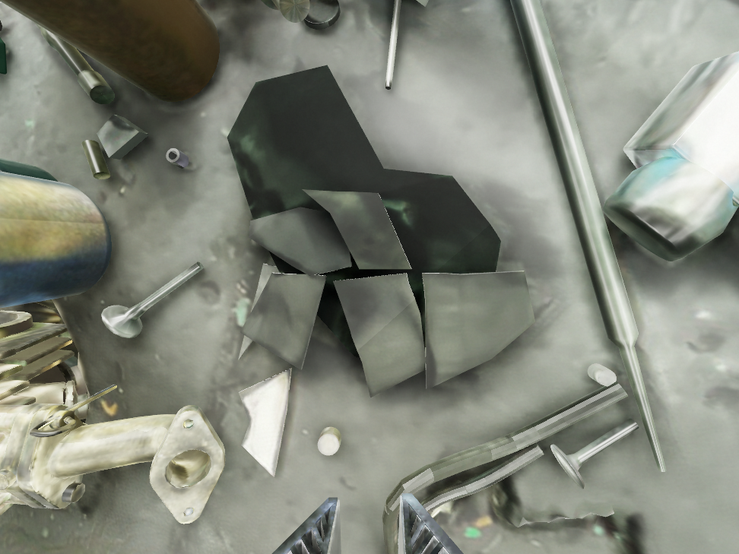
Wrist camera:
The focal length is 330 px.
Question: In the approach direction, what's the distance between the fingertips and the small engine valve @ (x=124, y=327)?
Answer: around 4.1 in

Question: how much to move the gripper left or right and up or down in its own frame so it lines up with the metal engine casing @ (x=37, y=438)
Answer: left: 6.5 in, down: 0.7 in

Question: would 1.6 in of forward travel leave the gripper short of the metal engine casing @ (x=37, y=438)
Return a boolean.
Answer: true

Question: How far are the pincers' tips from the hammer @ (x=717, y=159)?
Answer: around 7.1 in

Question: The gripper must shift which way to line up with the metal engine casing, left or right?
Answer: left

